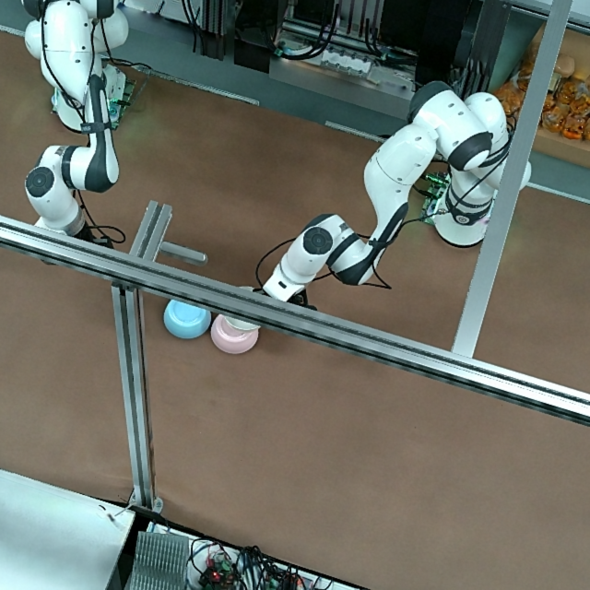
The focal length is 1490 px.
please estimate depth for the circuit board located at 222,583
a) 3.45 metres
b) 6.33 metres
a)
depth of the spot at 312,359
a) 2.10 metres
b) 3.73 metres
b)
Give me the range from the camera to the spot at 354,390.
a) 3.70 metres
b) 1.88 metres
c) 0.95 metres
a)
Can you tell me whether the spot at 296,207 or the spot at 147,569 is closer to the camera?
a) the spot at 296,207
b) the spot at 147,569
b)
